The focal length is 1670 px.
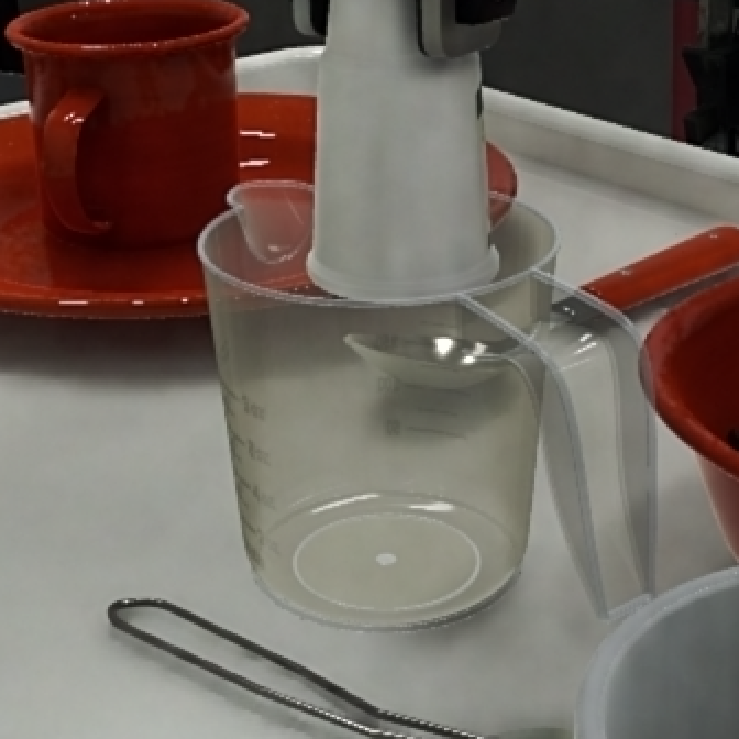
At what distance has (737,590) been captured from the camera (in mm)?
227

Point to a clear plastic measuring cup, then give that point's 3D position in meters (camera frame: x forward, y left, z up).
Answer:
[353, 520], at (0.370, 0.004, -0.033)

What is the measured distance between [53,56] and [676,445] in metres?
0.27

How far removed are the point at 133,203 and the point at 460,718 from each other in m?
0.30

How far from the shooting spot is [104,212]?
60.9 cm

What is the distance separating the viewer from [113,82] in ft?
1.94

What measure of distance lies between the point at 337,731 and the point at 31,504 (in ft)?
0.43

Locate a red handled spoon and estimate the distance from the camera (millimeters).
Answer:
[652, 280], 562 millimeters

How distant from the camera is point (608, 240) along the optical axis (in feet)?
2.06

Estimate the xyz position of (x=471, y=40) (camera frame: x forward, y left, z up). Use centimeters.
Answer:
(35.3, -2.2, 7.0)

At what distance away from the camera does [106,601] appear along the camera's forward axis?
40.3cm

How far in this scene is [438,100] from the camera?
1.170ft

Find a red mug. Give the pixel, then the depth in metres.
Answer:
(155, 161), 0.604 metres

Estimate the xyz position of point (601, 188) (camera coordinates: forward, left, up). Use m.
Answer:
(0.680, -0.094, 0.074)

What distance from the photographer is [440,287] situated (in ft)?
1.21

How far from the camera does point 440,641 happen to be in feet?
1.26

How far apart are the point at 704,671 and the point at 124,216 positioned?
417 millimetres
